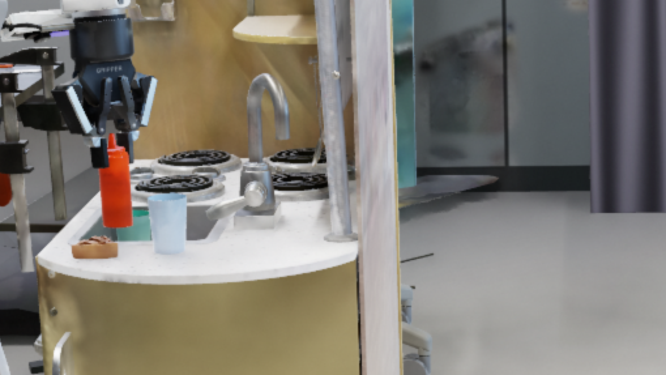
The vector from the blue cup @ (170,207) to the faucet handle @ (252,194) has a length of 0.5 feet.
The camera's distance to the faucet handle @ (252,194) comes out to 8.7 feet.
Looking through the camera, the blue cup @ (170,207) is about 8.3 feet away.
